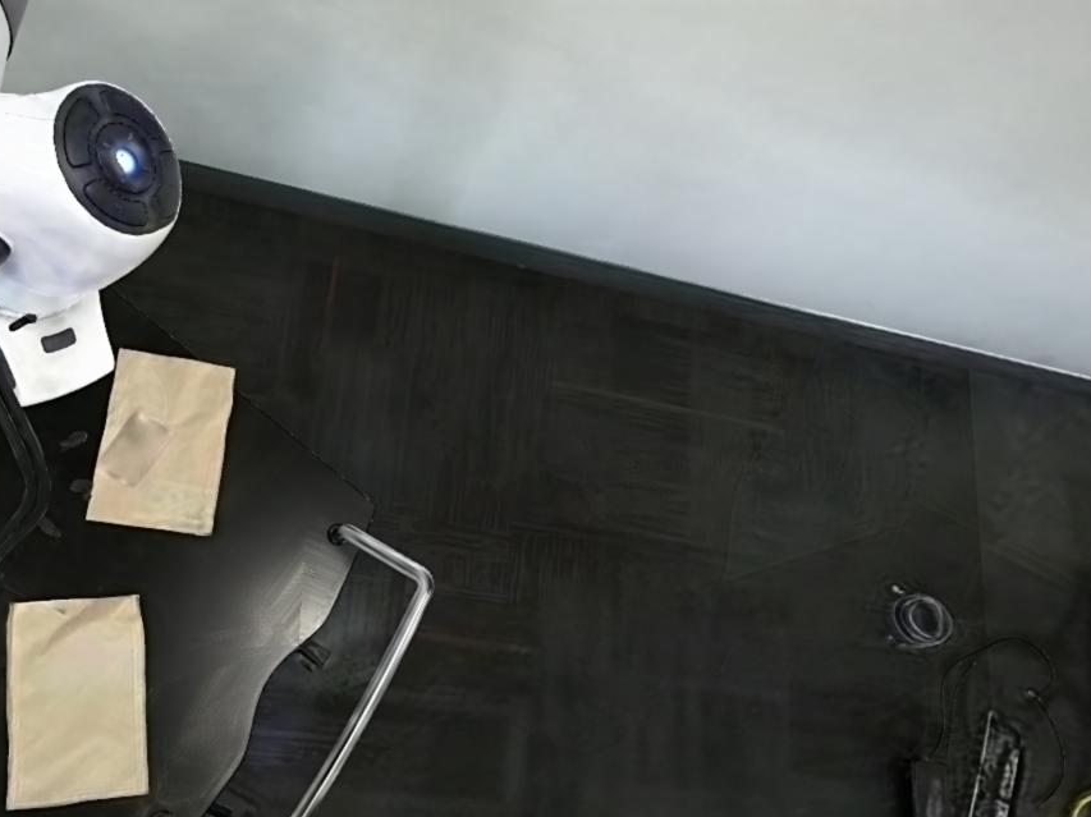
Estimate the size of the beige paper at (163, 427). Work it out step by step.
Real span ≈ 16.3 cm
Endpoints: (148, 527), (175, 358)
Span in the image = √((175 - 148)² + (527 - 358)²) = 171 px
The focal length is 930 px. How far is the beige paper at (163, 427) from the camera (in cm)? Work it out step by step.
Distance = focal length × real span / span in the image = 930 × 16.3 / 171 = 88.6 cm
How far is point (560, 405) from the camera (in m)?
2.08
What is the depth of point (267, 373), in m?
1.92
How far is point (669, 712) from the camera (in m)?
1.97
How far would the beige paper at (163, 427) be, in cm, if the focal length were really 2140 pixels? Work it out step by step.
Distance = focal length × real span / span in the image = 2140 × 16.3 / 171 = 204.0 cm
